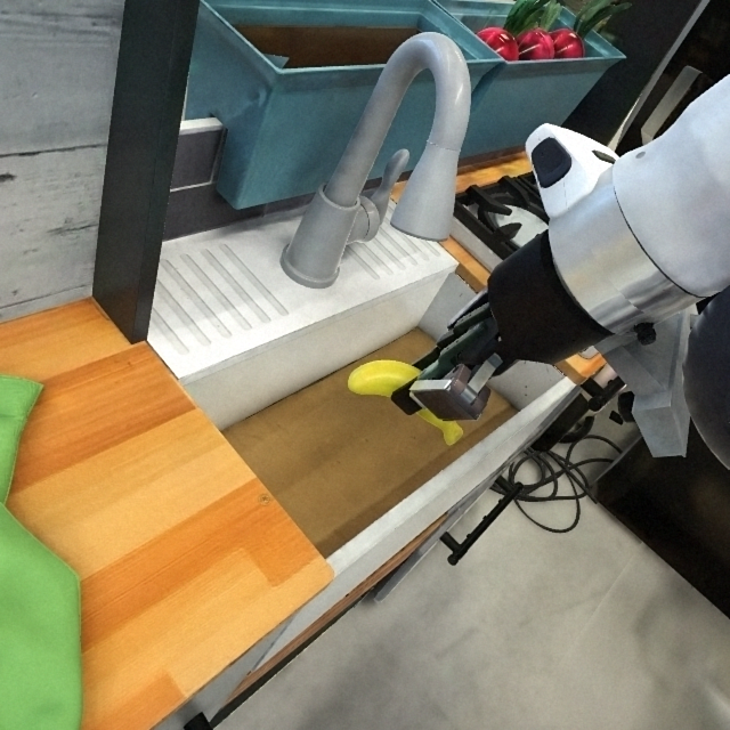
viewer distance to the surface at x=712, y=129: 29.5 centimeters.
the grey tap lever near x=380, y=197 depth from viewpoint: 54.2 centimeters.
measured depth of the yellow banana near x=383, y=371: 49.9 centimeters.
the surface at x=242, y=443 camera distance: 54.3 centimeters.
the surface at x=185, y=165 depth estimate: 46.5 centimeters.
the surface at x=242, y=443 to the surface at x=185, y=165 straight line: 21.9 centimeters.
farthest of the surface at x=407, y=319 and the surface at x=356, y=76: The surface at x=407, y=319.
